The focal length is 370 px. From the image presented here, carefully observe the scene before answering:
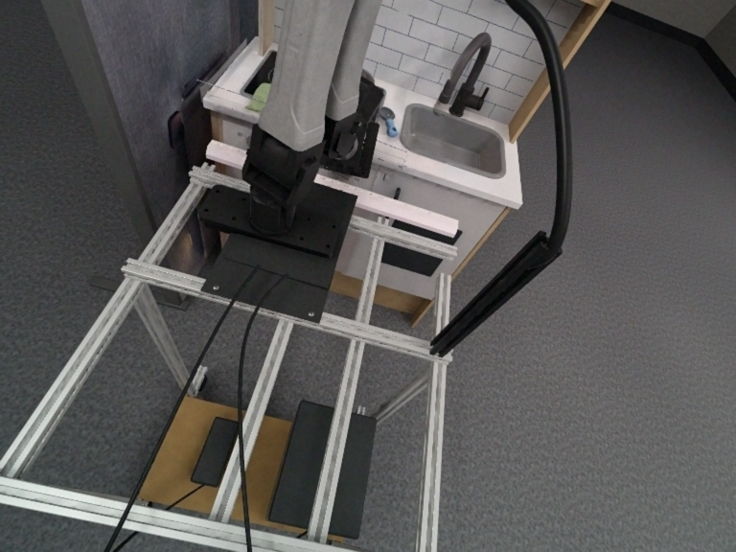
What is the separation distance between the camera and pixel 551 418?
4.068ft

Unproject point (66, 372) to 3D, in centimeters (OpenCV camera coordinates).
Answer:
(-34.1, 10.9, 42.0)

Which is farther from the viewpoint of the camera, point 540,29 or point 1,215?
point 1,215

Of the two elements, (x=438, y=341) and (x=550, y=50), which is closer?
(x=550, y=50)

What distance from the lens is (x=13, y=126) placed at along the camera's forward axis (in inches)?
52.67

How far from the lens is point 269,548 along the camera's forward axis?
369 millimetres

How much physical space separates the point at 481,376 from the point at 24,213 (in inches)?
61.67

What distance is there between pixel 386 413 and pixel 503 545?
595 millimetres

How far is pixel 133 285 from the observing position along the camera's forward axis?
0.493 meters

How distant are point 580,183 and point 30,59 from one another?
104.44 inches

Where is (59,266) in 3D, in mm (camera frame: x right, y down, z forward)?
(-919, -27, 1108)

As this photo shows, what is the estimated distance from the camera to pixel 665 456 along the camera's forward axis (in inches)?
49.94

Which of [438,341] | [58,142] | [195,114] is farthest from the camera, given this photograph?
[58,142]

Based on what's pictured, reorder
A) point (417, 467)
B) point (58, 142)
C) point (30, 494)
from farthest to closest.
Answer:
point (58, 142) → point (417, 467) → point (30, 494)

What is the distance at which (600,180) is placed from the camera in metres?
2.129

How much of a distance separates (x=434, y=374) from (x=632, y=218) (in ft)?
6.692

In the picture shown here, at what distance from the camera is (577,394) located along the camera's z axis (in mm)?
1316

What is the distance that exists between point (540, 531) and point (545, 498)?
9.0cm

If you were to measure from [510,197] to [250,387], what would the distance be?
842mm

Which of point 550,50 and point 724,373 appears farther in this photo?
point 724,373

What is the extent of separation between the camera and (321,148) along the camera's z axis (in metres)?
0.475

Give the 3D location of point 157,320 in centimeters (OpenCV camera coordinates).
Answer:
(-34.1, 7.2, 60.3)

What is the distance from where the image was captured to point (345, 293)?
4.238ft
